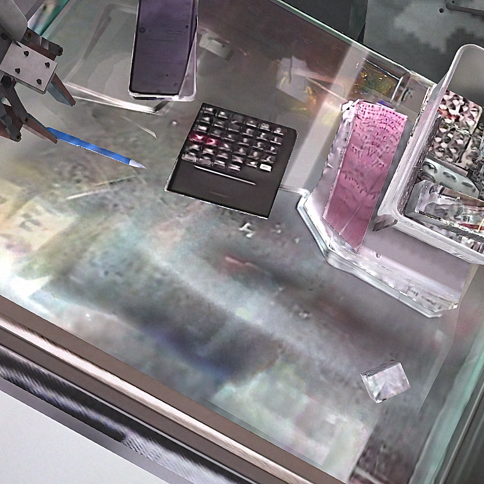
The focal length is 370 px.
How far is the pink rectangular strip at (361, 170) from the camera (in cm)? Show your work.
Actual size ≈ 18.4 cm
Endpoints: (338, 233), (385, 107)
Apparent size = sqrt((385 - 338)^2 + (233 - 107)^2) = 134 px
Distance = focal length * actual size / apparent size = 370 * 18.4 / 134 = 50.8 cm
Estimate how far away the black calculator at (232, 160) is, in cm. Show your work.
Actual size ≈ 13.6 cm
Endpoints: (182, 146), (283, 175)
Apparent size = sqrt((283 - 182)^2 + (175 - 146)^2) = 105 px
Distance = focal length * actual size / apparent size = 370 * 13.6 / 105 = 47.9 cm
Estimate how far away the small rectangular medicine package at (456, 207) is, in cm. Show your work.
Actual size ≈ 3.4 cm
Endpoints: (451, 222), (462, 194)
Apparent size = sqrt((462 - 451)^2 + (222 - 194)^2) = 30 px
Distance = focal length * actual size / apparent size = 370 * 3.4 / 30 = 41.9 cm
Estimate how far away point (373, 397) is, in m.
0.447
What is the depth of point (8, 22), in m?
0.287
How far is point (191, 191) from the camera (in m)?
0.457
